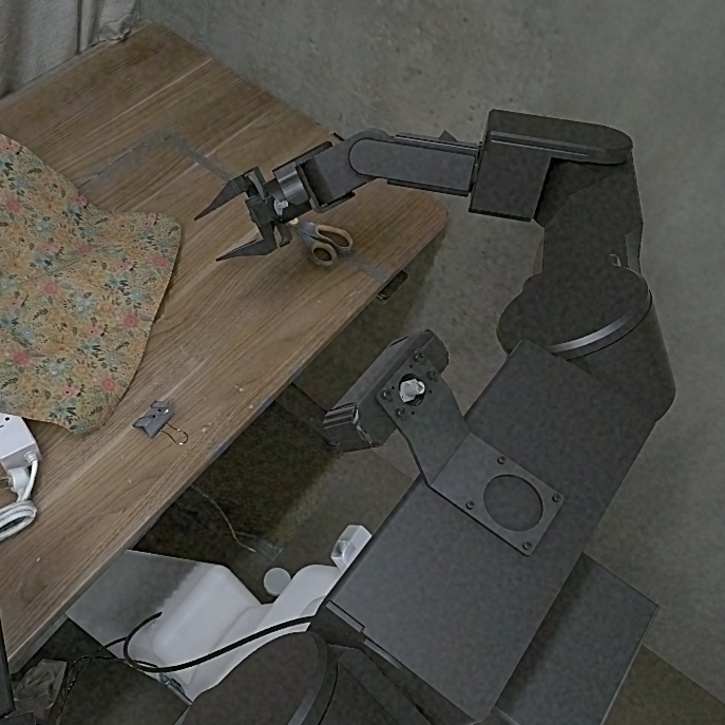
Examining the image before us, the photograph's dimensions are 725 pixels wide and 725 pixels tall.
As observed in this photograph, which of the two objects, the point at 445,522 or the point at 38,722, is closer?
the point at 445,522

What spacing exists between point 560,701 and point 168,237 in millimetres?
907

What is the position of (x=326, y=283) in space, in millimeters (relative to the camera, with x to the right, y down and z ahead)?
(-60, -126, 1210)

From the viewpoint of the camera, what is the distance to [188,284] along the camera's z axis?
1156mm

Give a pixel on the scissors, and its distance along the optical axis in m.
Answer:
(306, 231), 1.249 m

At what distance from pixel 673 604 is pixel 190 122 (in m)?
1.463

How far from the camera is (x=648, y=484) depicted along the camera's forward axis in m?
1.521

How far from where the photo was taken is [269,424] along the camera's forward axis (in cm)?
203.0

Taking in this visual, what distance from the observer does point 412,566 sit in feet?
1.469

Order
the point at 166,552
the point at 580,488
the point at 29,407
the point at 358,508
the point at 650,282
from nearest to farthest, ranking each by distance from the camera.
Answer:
1. the point at 580,488
2. the point at 29,407
3. the point at 650,282
4. the point at 166,552
5. the point at 358,508

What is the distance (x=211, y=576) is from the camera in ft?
4.288

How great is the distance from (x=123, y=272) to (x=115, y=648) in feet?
2.876

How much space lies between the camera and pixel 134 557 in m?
1.598

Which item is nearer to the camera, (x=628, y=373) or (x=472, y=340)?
(x=628, y=373)

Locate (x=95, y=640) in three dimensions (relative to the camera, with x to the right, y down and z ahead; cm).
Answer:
(-61.6, 64.0, 162.5)

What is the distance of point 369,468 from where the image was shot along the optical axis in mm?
2016

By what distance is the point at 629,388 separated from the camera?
1.945 feet

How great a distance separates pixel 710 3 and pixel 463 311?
67.8 centimetres
